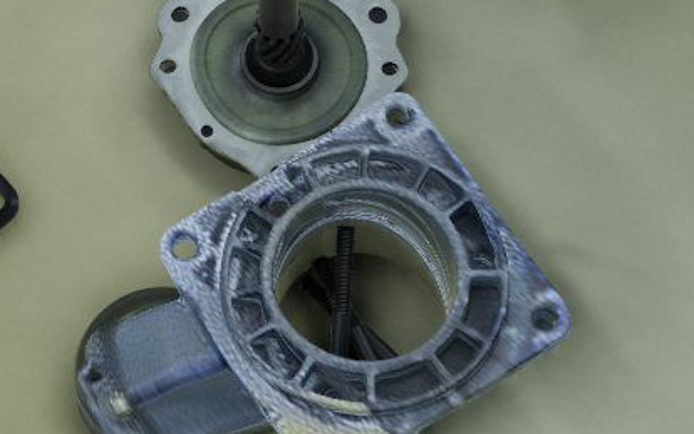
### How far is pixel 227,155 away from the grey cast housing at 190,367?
83 mm

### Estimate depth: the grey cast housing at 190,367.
845 mm

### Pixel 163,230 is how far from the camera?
909 mm

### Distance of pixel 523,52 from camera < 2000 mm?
yes

